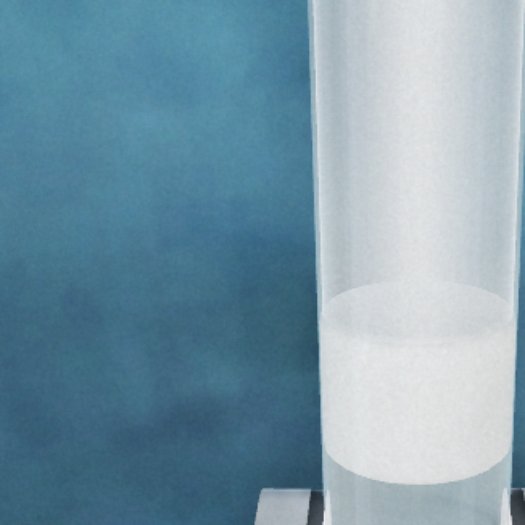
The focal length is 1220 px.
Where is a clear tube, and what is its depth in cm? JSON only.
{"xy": [390, 50], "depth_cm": 9.5}
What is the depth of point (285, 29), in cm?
12.9
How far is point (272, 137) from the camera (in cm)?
13.4
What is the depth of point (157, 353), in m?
0.146
